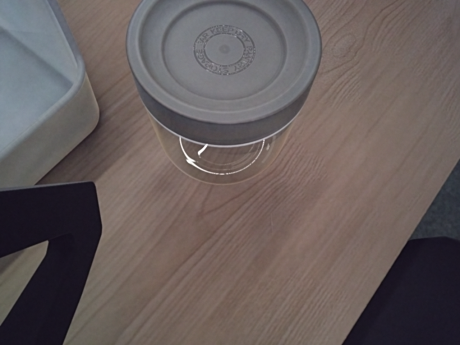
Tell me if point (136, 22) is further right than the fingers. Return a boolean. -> False
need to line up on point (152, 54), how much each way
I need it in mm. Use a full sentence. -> Aiming the tool tip at point (152, 54) without moving forward requires 48 mm left and 31 mm up.
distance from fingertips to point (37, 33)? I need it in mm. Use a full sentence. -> The gap from the gripper tips to point (37, 33) is around 185 mm.
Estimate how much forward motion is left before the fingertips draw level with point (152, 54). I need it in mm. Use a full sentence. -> Counting only the direction the gripper points, point (152, 54) is ahead of the jaw tips by 71 mm.
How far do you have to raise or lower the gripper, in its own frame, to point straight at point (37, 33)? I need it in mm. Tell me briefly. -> It's 39 mm up in the gripper's frame.
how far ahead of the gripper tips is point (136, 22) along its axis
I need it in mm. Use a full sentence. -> The approach-axis offset between the TCP and point (136, 22) is 76 mm.
